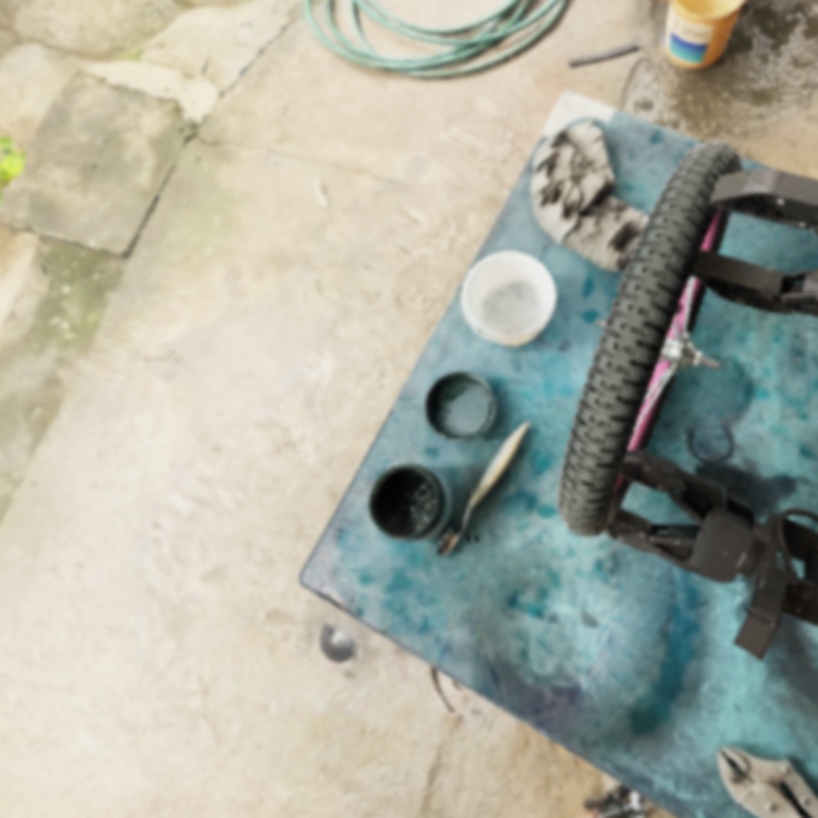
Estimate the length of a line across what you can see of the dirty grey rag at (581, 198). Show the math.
Actual size ≈ 21.7 cm
Edges: (548, 138), (620, 269)
Apparent size = √((620 − 548)² + (269 − 138)²) = 149 px
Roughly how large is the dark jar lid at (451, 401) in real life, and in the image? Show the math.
Actual size ≈ 9.3 cm
Edges: (428, 390), (492, 422)
Apparent size = √((492 − 428)² + (422 − 390)²) = 72 px
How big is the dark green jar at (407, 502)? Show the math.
Actual size ≈ 9.6 cm
Edges: (368, 502), (451, 502)
Apparent size = 451 − 368 = 83 px
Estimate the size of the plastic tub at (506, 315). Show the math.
Actual size ≈ 11.7 cm
Edges: (463, 298), (556, 298)
Apparent size = 556 − 463 = 93 px
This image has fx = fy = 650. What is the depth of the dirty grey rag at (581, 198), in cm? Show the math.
Depth = focal length × actual size ÷ apparent size = 650 × 21.7 ÷ 149 = 94.7 cm
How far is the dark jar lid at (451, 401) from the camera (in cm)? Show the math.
Depth = focal length × actual size ÷ apparent size = 650 × 9.3 ÷ 72 = 84.0 cm
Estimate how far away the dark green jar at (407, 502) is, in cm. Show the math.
Depth = focal length × actual size ÷ apparent size = 650 × 9.6 ÷ 83 = 75.2 cm
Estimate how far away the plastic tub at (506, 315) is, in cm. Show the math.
Depth = focal length × actual size ÷ apparent size = 650 × 11.7 ÷ 93 = 81.8 cm
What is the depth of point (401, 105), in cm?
178.2
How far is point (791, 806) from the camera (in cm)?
66.1
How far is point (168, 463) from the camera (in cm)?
156.8
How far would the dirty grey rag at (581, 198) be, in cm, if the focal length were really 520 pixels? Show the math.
Depth = focal length × actual size ÷ apparent size = 520 × 21.7 ÷ 149 = 75.7 cm
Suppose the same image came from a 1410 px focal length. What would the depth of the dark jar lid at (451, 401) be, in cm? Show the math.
Depth = focal length × actual size ÷ apparent size = 1410 × 9.3 ÷ 72 = 182.1 cm
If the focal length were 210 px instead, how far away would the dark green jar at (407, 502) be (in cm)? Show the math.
Depth = focal length × actual size ÷ apparent size = 210 × 9.6 ÷ 83 = 24.3 cm
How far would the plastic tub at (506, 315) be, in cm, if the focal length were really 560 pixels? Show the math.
Depth = focal length × actual size ÷ apparent size = 560 × 11.7 ÷ 93 = 70.5 cm
